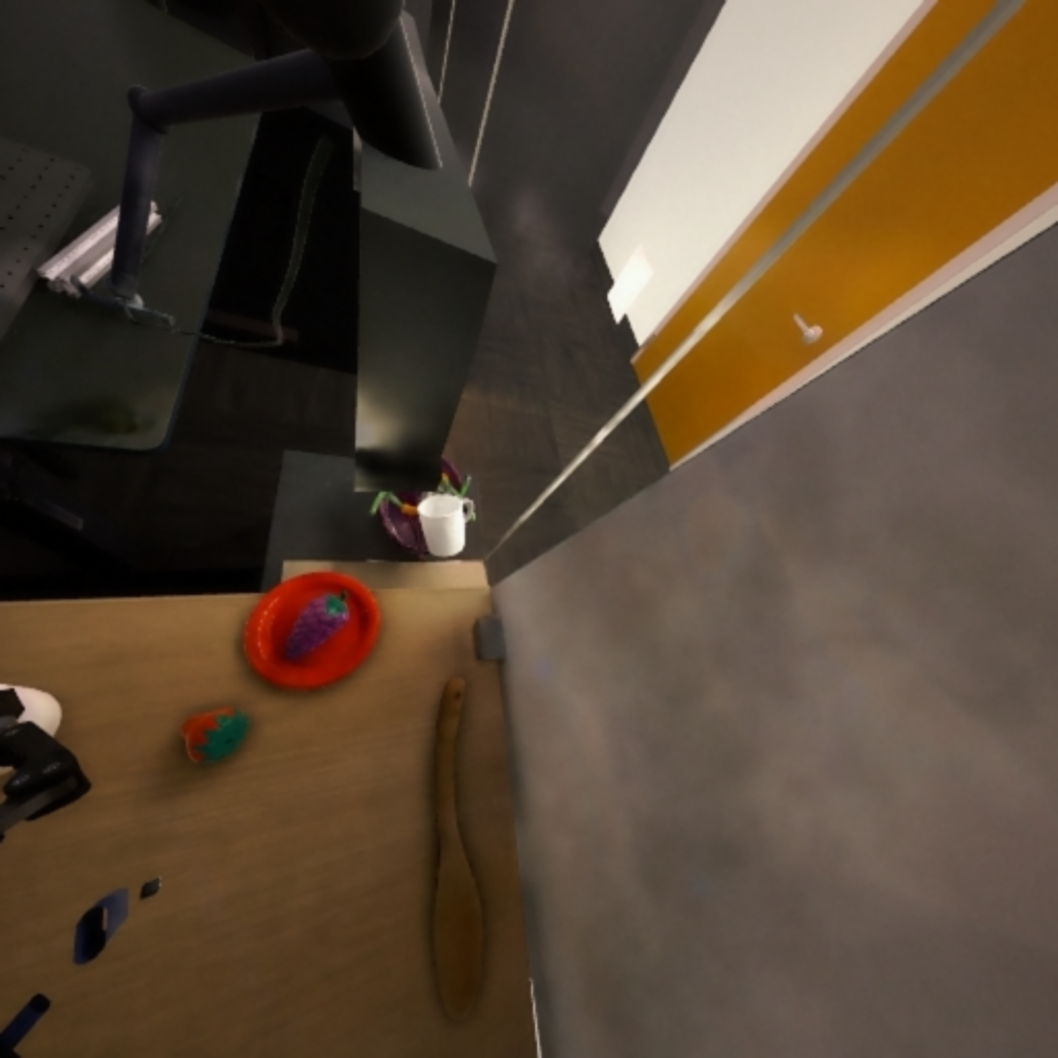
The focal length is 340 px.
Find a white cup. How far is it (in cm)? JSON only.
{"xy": [437, 523], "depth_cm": 53.4}
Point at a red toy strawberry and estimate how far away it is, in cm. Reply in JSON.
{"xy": [218, 740], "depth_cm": 30.6}
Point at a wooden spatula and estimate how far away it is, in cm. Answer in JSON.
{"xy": [457, 899], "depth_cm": 35.2}
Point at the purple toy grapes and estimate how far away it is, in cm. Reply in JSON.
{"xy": [304, 633], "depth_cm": 36.8}
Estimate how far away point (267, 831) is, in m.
0.323
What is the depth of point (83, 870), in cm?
27.2
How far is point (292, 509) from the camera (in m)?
0.605
